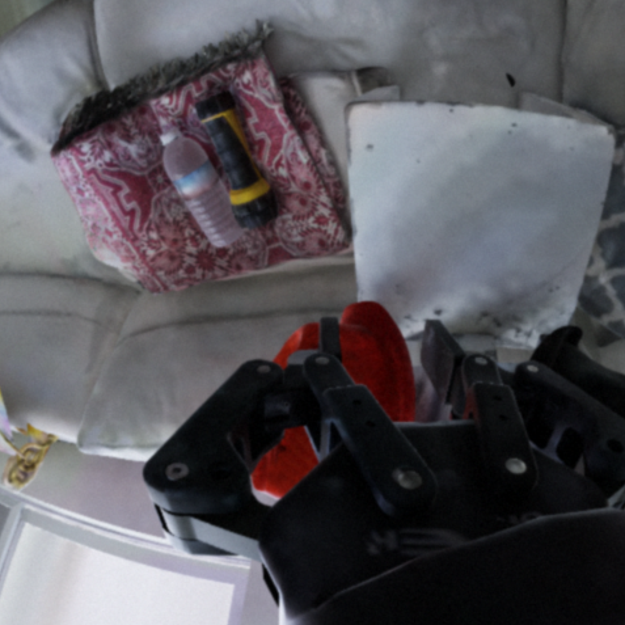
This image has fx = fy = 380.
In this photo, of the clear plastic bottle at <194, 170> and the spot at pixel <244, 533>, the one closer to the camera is the spot at pixel <244, 533>.
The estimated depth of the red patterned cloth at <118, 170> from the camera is 47.7 cm.
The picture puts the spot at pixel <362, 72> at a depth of 47.1 cm.
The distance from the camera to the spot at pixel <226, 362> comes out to 57.8 cm.
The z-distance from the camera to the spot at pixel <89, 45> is 50.6 cm.
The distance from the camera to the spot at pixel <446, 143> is 31.2 cm.
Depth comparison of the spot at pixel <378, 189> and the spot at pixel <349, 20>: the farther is the spot at pixel <349, 20>.
